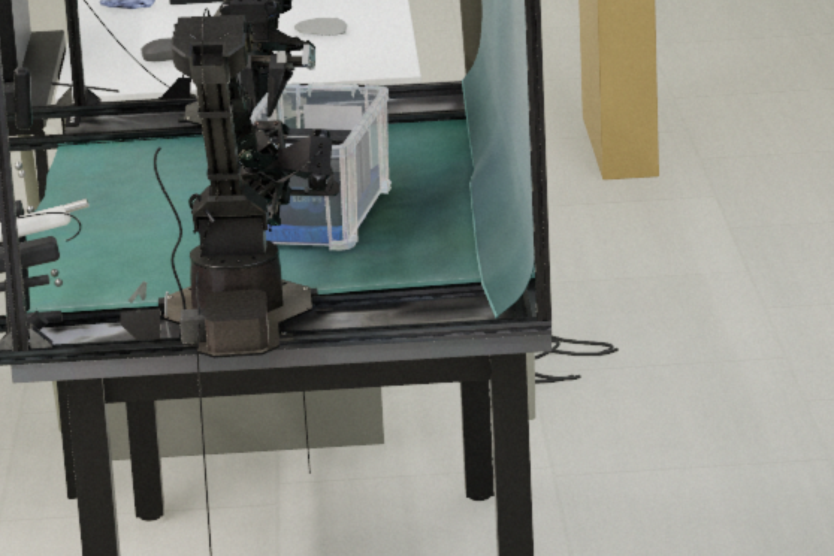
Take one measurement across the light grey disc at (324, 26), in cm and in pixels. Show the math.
Physical size ~ 10.0 cm
Opposite edges: (294, 26), (346, 26)
Size in pixels = 346 - 294 = 52 px
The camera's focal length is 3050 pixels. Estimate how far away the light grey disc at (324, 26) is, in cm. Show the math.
Distance from the camera = focal length * physical size / size in pixels = 3050 * 10.0 / 52 = 586.5 cm
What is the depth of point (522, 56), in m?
4.234
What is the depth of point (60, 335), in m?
4.258
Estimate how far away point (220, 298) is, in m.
4.137
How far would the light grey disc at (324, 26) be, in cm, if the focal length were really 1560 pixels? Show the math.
Distance from the camera = focal length * physical size / size in pixels = 1560 * 10.0 / 52 = 300.0 cm
